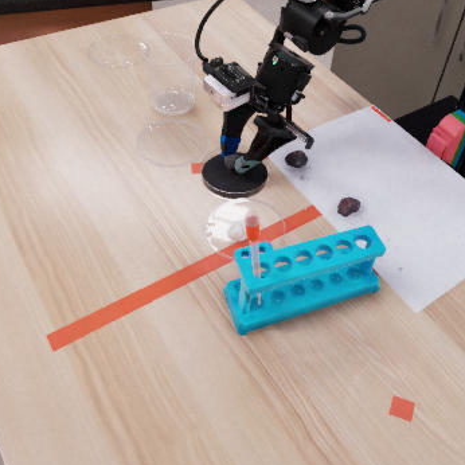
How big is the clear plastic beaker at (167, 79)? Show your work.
Physical size: about 11.4 cm
Edges: (167, 32), (167, 113)
Apparent size = 113 - 32 = 81 px
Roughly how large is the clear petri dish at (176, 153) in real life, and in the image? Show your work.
Physical size: about 9.2 cm
Edges: (137, 143), (206, 143)
Apparent size = 206 - 137 = 69 px
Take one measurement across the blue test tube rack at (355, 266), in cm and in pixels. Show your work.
Physical size: about 17.2 cm
Edges: (224, 297), (384, 245)
Apparent size = sqrt((384 - 224)^2 + (297 - 245)^2) = 168 px
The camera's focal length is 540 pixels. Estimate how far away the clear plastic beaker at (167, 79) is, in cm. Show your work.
Depth = focal length * physical size / apparent size = 540 * 11.4 / 81 = 76.0 cm
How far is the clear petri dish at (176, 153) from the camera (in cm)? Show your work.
Depth = focal length * physical size / apparent size = 540 * 9.2 / 69 = 72.0 cm
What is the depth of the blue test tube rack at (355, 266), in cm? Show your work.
Depth = focal length * physical size / apparent size = 540 * 17.2 / 168 = 55.3 cm
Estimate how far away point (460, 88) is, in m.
1.463
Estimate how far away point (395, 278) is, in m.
0.605
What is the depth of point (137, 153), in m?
0.706
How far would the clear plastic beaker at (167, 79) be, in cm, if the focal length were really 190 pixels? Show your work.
Depth = focal length * physical size / apparent size = 190 * 11.4 / 81 = 26.7 cm
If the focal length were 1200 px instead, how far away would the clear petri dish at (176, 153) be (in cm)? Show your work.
Depth = focal length * physical size / apparent size = 1200 * 9.2 / 69 = 160.0 cm
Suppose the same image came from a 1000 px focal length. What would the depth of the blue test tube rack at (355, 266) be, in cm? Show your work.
Depth = focal length * physical size / apparent size = 1000 * 17.2 / 168 = 102.4 cm
